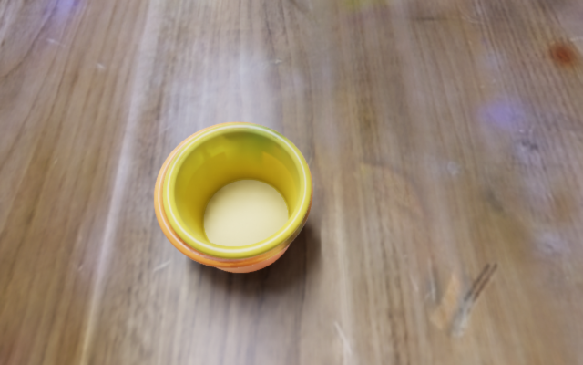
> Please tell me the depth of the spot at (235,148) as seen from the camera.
roughly 17.5 centimeters
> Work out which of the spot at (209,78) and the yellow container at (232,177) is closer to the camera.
the yellow container at (232,177)
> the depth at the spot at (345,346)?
roughly 17.2 centimeters
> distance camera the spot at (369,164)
roughly 20.9 centimeters
